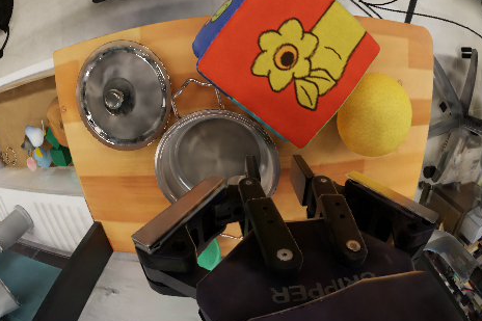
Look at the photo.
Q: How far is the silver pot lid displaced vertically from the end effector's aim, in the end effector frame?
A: up 2 inches
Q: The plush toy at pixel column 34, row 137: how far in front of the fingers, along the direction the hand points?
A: ~4 inches
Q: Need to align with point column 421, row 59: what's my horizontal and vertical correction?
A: right 6 inches / up 4 inches
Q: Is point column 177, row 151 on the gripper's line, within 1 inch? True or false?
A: false
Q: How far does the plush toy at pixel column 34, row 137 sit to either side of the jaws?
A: left 13 inches
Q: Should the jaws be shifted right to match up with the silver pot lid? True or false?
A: false
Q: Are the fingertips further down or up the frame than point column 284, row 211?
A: up
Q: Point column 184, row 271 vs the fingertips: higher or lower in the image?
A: lower
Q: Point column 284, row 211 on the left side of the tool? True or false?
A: false
